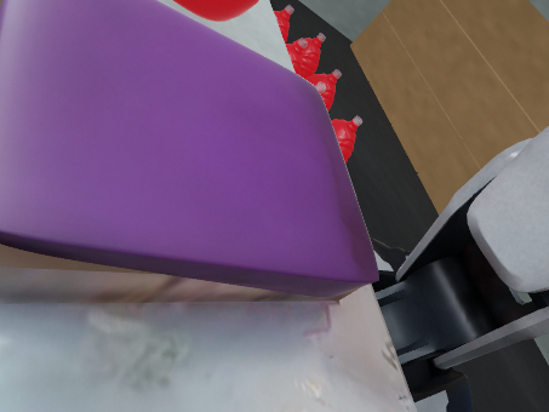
lens-to-spot at pixel (232, 170) distance: 13 cm.
camera-to-spot at pixel (447, 322) distance: 74 cm.
the spot at pixel (310, 114) depth (from camera): 18 cm.
